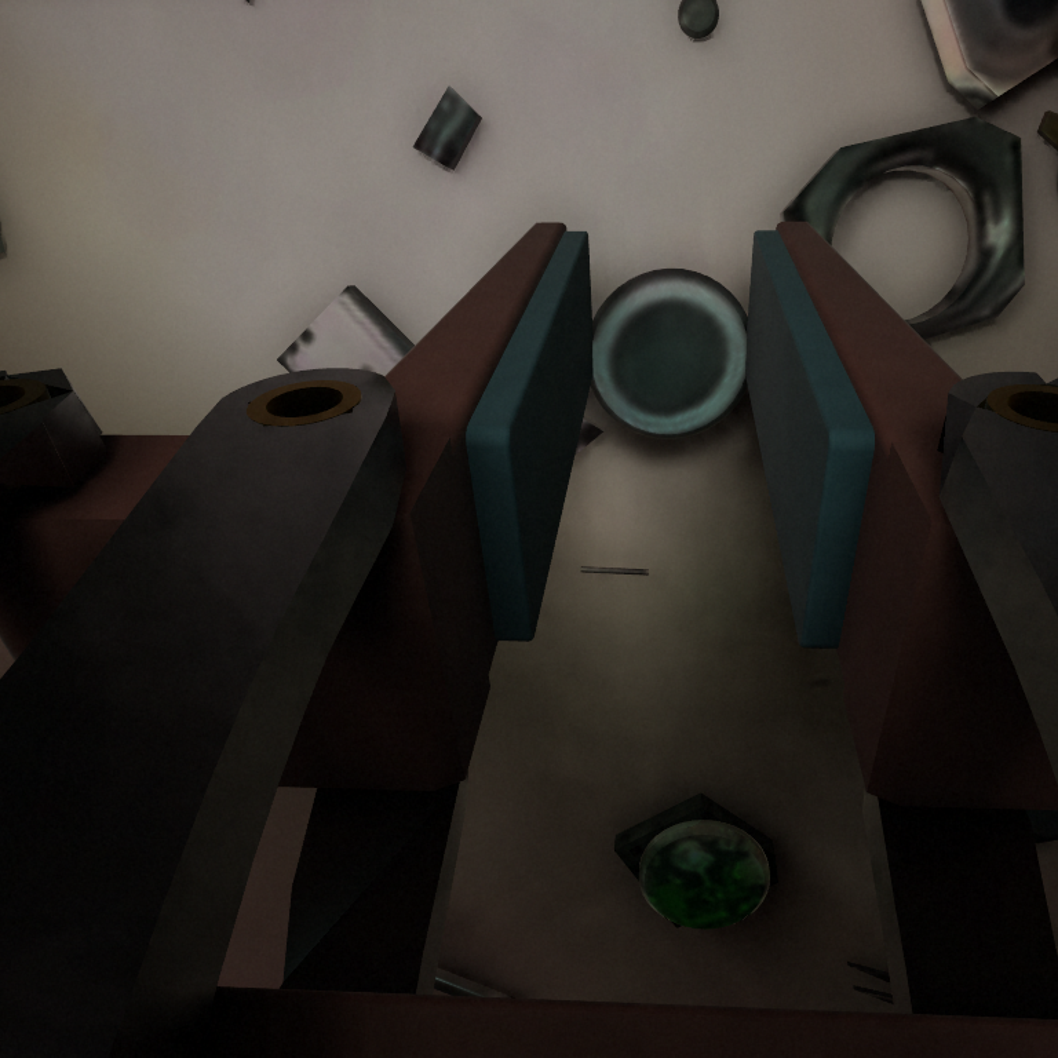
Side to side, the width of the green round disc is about 0.026 m.
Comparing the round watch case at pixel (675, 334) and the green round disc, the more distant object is the green round disc.
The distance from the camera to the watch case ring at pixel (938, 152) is 0.112 m.
